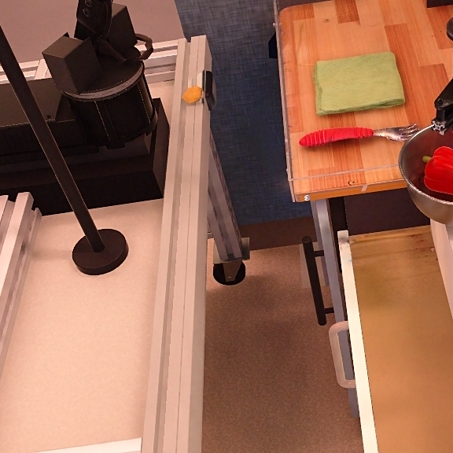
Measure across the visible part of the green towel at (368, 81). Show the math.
Actual size: about 10.4 cm
Endpoints: (315, 88), (401, 77)
Apparent size = sqrt((401 - 315)^2 + (88 - 77)^2) = 87 px
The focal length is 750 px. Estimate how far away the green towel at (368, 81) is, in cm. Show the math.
Distance = focal length * actual size / apparent size = 750 * 10.4 / 87 = 89.7 cm
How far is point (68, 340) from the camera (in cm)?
75.6
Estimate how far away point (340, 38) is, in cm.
99.4
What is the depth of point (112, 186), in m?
0.869
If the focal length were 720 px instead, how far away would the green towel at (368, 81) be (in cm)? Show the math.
Distance = focal length * actual size / apparent size = 720 * 10.4 / 87 = 86.1 cm
